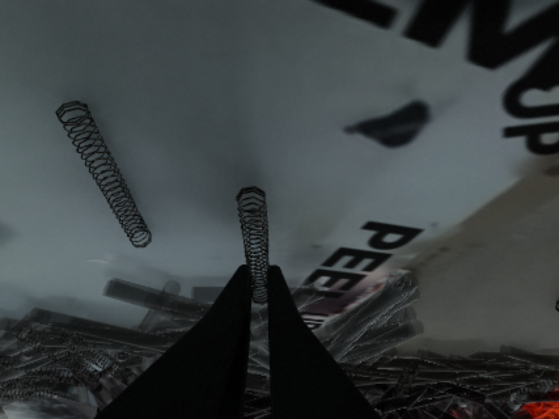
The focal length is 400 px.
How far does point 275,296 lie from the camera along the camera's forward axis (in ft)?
0.35

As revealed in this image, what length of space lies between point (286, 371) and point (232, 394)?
42 millimetres

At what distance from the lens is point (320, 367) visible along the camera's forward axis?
7.6cm

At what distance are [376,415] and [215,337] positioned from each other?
3.7 centimetres

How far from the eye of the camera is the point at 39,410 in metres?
0.31

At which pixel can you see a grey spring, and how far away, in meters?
[238, 197], 0.095 meters

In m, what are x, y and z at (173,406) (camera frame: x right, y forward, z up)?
(-0.018, 0.066, -0.033)

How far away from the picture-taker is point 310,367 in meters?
0.08

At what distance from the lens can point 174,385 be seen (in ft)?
0.23

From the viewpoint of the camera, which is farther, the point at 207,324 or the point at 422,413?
the point at 422,413

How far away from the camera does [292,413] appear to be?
65 mm

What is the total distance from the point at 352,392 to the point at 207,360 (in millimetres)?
28

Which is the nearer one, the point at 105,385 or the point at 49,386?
the point at 105,385

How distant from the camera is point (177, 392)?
0.229 ft

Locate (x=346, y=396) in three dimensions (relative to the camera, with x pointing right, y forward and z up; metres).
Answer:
(0.011, 0.069, -0.032)

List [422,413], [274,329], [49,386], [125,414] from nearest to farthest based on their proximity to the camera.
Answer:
[125,414]
[274,329]
[49,386]
[422,413]

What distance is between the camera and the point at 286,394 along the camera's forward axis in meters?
0.07
